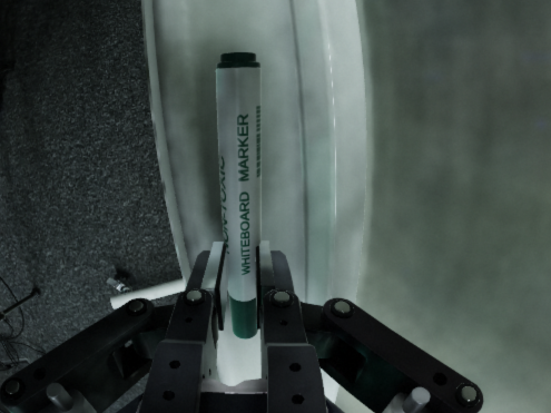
Operator: I need the depth offset of the point at column 13, row 215 relative to the point at column 192, row 76, please. Roughly is fine.
Robot: 42 cm
Operator: Let me check the distance from the point at column 192, row 76 to the point at column 390, row 281. Roughly is fine.
Robot: 52 cm
Operator: Can you tell me whether the point at column 60, row 17 or the point at column 522, row 194 is closer to the camera?
Robot: the point at column 522, row 194
Operator: Estimate the distance between the camera and the point at column 444, row 138. Roughly is fine.
Robot: 34 cm
